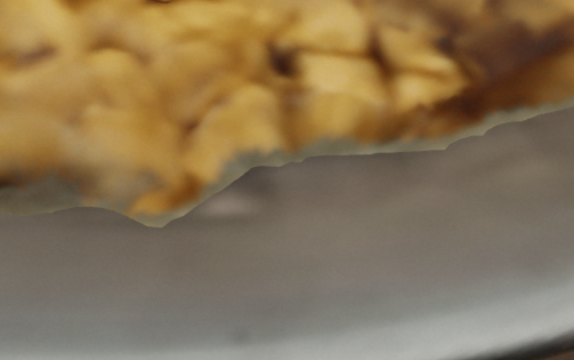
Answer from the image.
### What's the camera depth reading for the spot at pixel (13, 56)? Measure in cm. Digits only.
18.8

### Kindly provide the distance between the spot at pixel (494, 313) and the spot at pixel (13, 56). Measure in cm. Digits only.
11.0

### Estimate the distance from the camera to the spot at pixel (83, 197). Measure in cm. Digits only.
18.2

